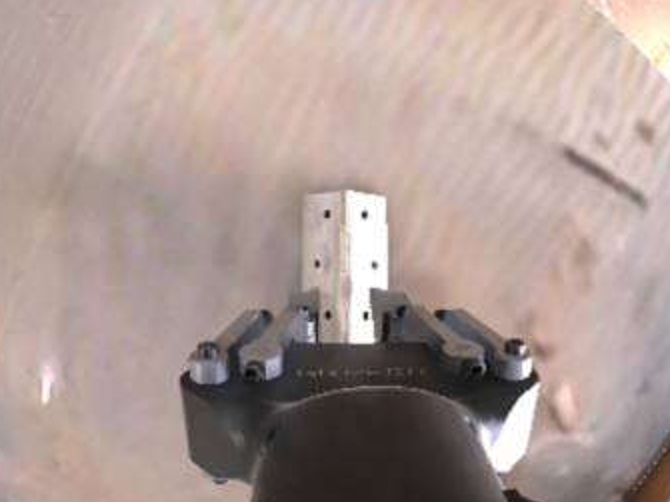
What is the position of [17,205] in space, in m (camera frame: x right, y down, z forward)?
(-0.196, -0.025, 0.261)

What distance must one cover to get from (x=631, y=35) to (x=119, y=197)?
1343 mm

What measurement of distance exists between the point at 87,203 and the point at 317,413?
231 millimetres

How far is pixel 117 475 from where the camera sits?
25.6cm

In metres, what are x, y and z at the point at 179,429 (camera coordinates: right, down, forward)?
(-0.087, 0.102, 0.259)

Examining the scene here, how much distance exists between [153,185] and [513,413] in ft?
0.738

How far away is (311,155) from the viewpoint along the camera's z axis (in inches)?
10.53

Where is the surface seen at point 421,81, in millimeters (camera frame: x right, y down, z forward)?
(50, -97, 271)

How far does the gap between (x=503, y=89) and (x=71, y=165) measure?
26.2cm

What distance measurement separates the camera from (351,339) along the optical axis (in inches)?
9.33

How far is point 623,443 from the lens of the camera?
0.265 m

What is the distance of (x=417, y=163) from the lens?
0.882 feet

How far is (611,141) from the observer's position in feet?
0.896

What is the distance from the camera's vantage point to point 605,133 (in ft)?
0.897

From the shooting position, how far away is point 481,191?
10.60 inches

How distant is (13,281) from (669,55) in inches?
58.90

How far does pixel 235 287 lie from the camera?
26.3 centimetres

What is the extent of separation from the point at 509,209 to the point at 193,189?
0.584 feet
